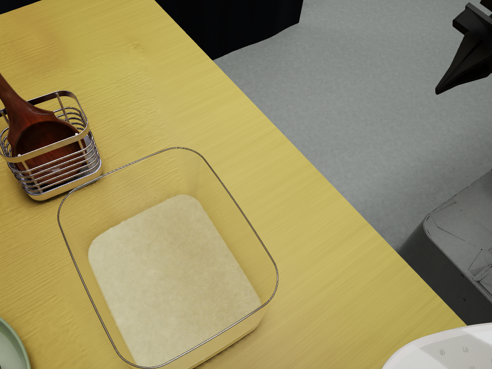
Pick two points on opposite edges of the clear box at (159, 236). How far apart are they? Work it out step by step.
Physical size ≈ 21.4 cm
Endpoints: (124, 165), (218, 353)
Size in pixels = √((218 − 124)² + (353 − 165)²) = 210 px
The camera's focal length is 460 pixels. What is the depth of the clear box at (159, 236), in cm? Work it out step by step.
Depth = focal length × physical size / size in pixels = 460 × 21.4 / 210 = 46.9 cm
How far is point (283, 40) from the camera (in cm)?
186.5
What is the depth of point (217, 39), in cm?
170.0
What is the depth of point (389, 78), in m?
1.79
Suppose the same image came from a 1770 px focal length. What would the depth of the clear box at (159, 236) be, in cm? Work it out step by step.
Depth = focal length × physical size / size in pixels = 1770 × 21.4 / 210 = 180.4 cm
